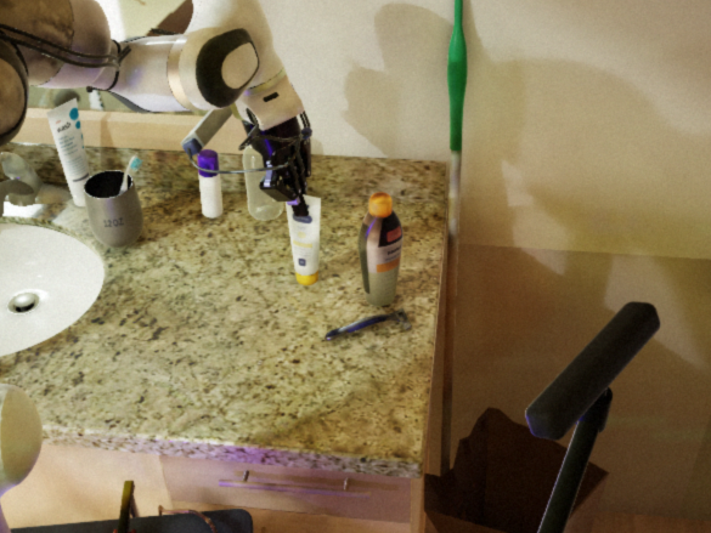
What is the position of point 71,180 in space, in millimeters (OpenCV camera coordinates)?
(-482, -146, 1620)

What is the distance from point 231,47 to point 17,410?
0.517 m

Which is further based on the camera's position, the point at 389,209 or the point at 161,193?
the point at 161,193

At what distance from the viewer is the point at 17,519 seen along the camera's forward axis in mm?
1489

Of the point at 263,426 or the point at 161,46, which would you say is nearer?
the point at 161,46

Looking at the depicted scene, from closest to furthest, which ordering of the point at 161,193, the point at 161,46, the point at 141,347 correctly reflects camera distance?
the point at 161,46, the point at 141,347, the point at 161,193

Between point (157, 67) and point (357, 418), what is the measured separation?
524mm

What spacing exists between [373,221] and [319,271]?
204mm

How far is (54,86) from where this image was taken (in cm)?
99.8

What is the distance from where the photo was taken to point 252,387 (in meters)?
1.330

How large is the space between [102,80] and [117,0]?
1.255 feet

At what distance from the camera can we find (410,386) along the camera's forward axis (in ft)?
4.347

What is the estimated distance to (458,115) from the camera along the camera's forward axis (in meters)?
1.486

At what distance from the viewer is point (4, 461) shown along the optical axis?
86.3 centimetres

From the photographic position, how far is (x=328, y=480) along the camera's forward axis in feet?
4.346

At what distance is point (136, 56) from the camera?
1.201 meters

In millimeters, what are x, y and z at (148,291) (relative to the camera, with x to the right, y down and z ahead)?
(-321, 40, 1487)
